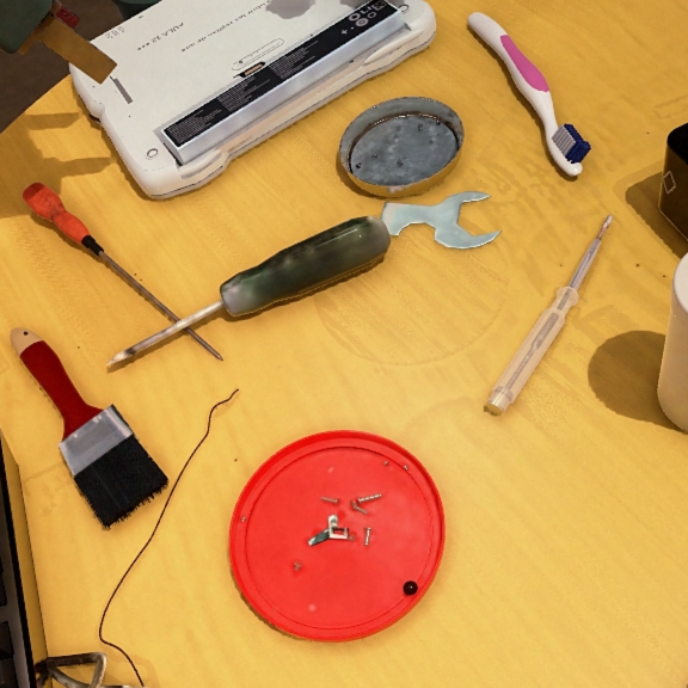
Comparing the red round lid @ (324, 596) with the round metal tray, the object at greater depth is the round metal tray.
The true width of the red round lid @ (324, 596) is 12.1 centimetres.
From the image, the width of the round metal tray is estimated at 8.8 centimetres.
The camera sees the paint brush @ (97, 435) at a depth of 55.6 centimetres.
